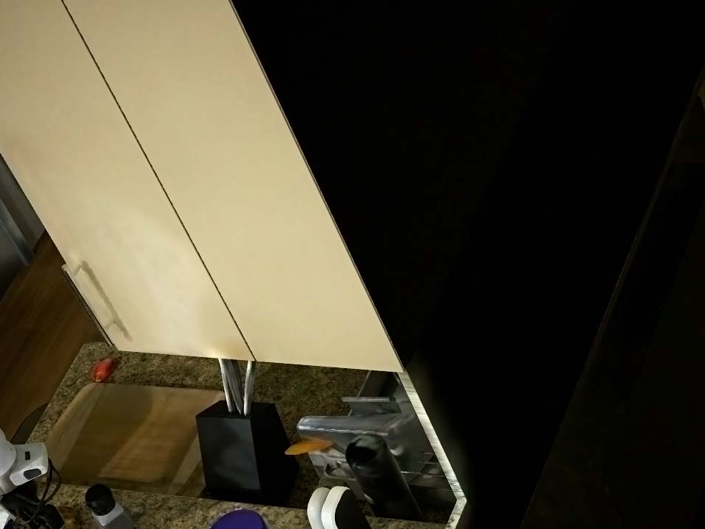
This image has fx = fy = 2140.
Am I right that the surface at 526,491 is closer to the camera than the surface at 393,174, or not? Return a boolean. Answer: false
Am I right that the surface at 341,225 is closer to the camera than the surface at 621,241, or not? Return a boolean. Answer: true
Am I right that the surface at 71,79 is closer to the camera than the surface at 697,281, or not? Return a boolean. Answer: true
